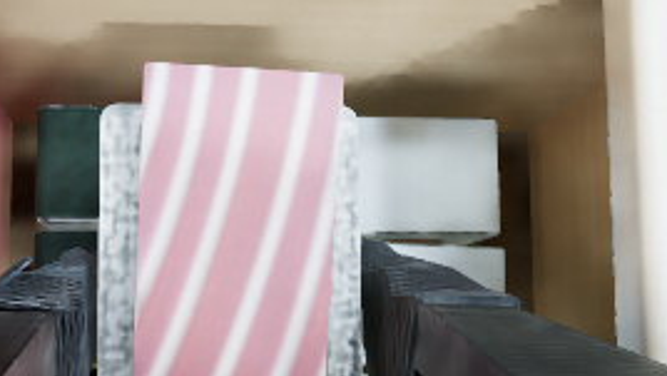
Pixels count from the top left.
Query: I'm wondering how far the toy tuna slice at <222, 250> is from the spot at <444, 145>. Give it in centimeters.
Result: About 6.7 centimeters.
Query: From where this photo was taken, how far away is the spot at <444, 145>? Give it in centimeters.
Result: About 17.6 centimeters.
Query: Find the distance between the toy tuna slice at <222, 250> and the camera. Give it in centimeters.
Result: About 12.0 centimeters.
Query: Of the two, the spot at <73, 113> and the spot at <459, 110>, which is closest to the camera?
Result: The spot at <73, 113>.
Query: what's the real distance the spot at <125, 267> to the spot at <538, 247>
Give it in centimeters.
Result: About 10.8 centimeters.
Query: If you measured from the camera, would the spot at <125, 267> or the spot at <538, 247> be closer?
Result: The spot at <125, 267>.
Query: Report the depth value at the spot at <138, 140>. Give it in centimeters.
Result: About 13.2 centimeters.
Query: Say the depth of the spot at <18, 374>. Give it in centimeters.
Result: About 9.5 centimeters.
